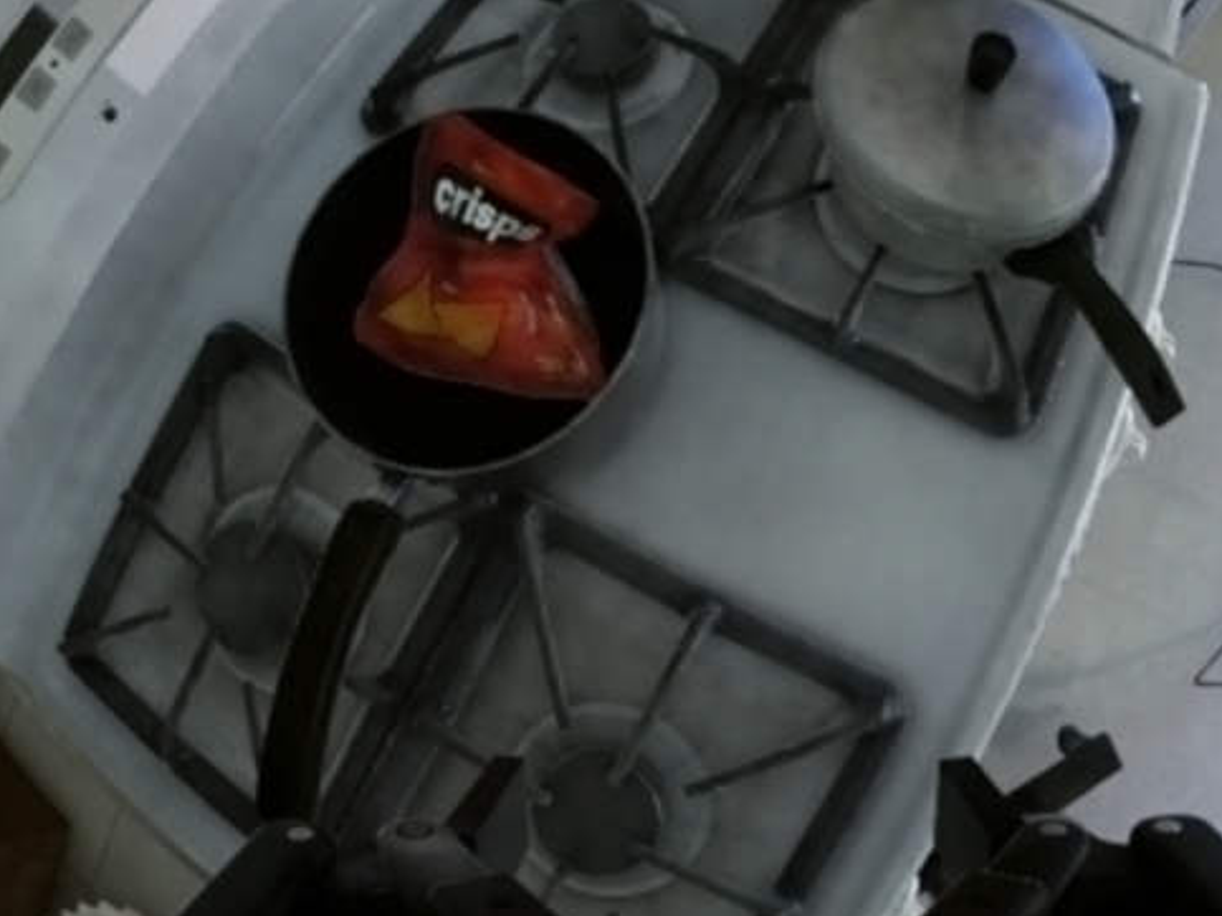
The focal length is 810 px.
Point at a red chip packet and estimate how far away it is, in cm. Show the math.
Location: (492, 236)
Edge pixels: (468, 382), (545, 169)
Size in pixels = sqrt((545 - 468)^2 + (382 - 169)^2) = 226 px
Actual size ≈ 10.8 cm
Distance = focal length * actual size / size in pixels = 810 * 10.8 / 226 = 38.7 cm
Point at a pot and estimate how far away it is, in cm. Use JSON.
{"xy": [1081, 289], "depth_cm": 36.1}
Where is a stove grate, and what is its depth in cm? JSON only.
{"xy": [694, 234], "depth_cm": 43.1}
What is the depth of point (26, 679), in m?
0.374
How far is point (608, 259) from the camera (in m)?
0.446
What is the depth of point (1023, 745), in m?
1.184
